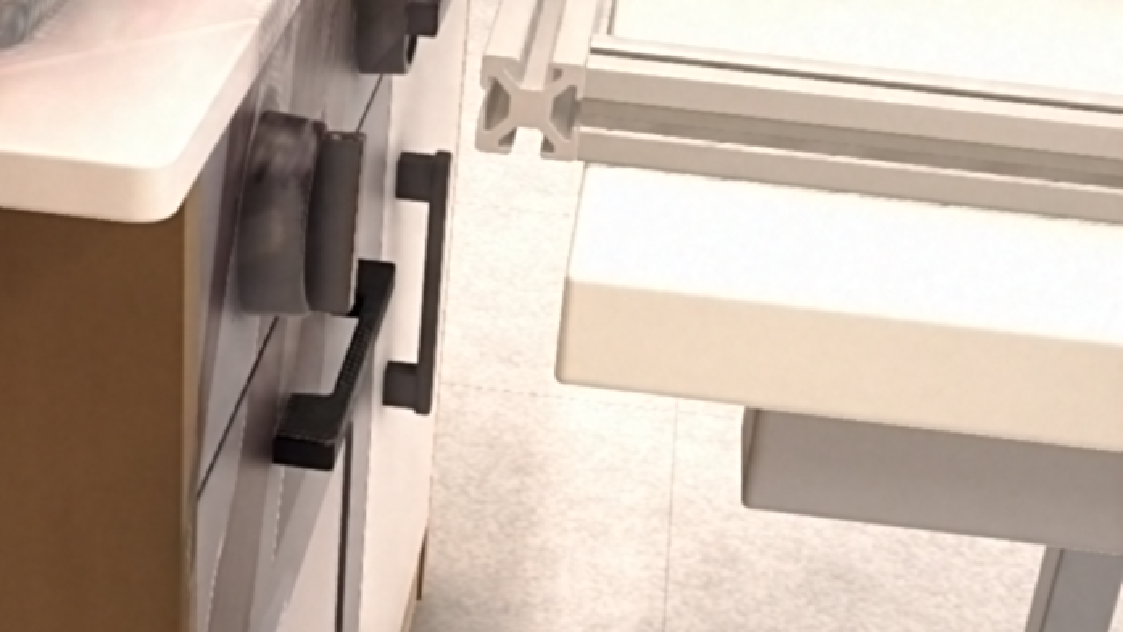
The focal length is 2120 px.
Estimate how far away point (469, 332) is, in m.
1.50
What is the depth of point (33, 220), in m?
0.43
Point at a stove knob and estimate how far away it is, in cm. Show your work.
Position in the image: (326, 191)
Endpoints: (291, 317), (308, 118)
Span in pixels = sqrt((308 - 291)^2 + (317 - 118)^2) = 200 px
Physical span ≈ 4.7 cm
Distance from the camera = focal length * physical span / span in pixels = 2120 * 4.7 / 200 = 49.8 cm
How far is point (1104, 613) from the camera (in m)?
1.00
